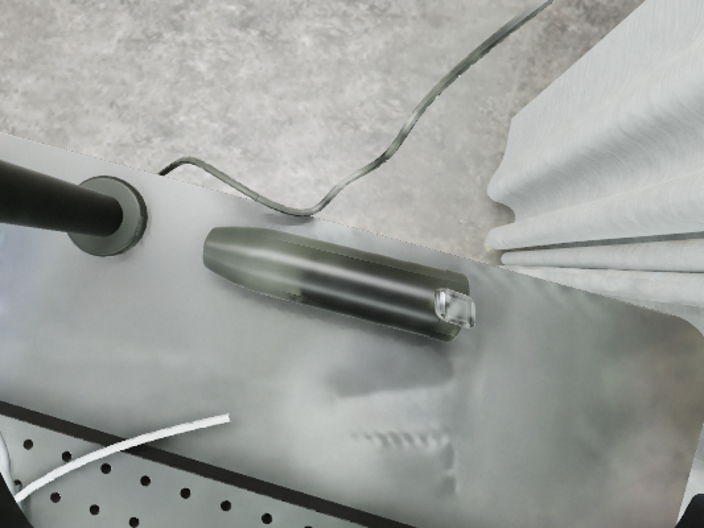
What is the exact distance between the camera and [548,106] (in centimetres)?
98.8

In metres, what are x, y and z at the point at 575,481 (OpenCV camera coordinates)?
(0.133, 0.130, 0.280)

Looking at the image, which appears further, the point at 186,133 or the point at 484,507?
the point at 186,133

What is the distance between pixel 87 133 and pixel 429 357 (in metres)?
1.352

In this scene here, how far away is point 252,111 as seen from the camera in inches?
49.72

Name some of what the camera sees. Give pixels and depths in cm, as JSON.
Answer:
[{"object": "dark cylinder", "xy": [276, 271], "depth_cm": 24.5}]

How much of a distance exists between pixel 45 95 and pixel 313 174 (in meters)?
0.823

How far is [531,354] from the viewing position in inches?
11.11

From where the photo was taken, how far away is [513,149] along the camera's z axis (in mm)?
1145

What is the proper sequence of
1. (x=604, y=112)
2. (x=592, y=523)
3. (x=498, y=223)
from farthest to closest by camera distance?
1. (x=498, y=223)
2. (x=604, y=112)
3. (x=592, y=523)

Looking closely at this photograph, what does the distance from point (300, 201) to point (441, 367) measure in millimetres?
1020

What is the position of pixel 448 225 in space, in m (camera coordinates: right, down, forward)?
(0.258, -0.105, 1.242)

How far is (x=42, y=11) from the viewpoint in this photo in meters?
1.285

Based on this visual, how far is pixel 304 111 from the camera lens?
1.259m

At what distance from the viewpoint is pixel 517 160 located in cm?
106.0

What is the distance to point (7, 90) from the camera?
1284 millimetres

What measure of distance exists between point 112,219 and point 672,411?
35.3 centimetres
